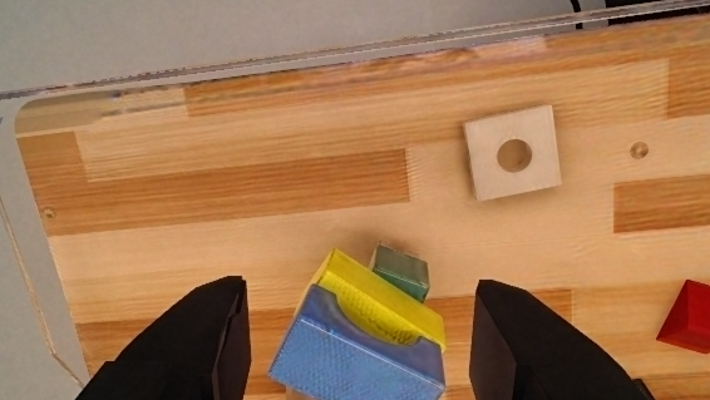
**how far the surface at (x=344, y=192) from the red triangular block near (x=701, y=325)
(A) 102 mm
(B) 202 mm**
B

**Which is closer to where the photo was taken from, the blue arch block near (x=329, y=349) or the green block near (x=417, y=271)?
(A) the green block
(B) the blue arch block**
B

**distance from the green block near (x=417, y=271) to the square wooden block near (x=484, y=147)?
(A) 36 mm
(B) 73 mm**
B

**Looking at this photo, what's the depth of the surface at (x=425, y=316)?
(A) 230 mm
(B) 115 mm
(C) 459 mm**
A

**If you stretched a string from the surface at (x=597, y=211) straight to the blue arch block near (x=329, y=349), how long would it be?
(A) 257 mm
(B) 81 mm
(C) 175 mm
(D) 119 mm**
C

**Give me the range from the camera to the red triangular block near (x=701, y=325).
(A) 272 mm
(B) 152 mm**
A

